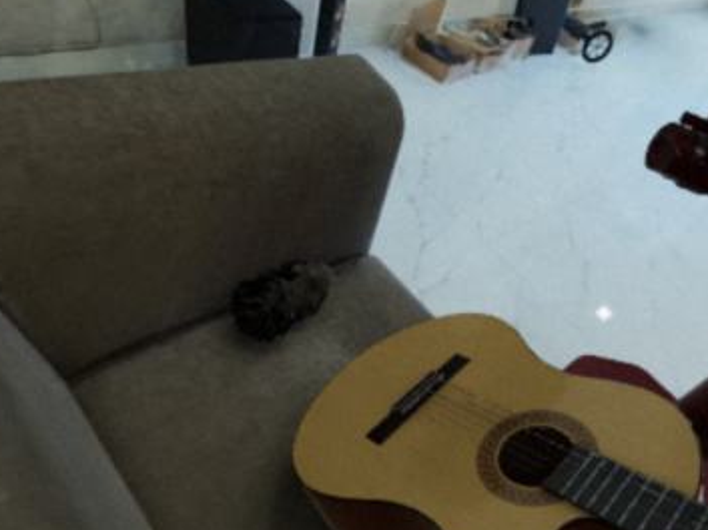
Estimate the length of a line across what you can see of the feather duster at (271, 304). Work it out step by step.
Physical size ≈ 20.1 cm
Edge pixels: (232, 321), (334, 278)
Size in the image = √((334 − 232)² + (321 − 278)²) = 111 px
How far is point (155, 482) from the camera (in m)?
0.708
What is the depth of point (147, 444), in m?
0.735
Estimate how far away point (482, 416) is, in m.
0.635
